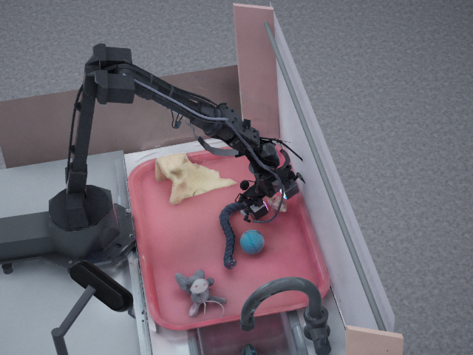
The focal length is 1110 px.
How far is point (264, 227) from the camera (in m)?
1.93
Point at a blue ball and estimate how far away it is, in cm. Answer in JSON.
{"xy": [254, 245], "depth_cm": 186.4}
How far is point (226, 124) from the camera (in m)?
1.76
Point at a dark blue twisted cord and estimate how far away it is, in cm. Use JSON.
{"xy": [225, 217], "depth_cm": 193.6}
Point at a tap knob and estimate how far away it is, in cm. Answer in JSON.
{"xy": [321, 347], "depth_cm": 170.8}
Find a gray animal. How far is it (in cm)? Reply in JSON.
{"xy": [196, 285], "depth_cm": 179.1}
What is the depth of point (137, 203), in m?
1.98
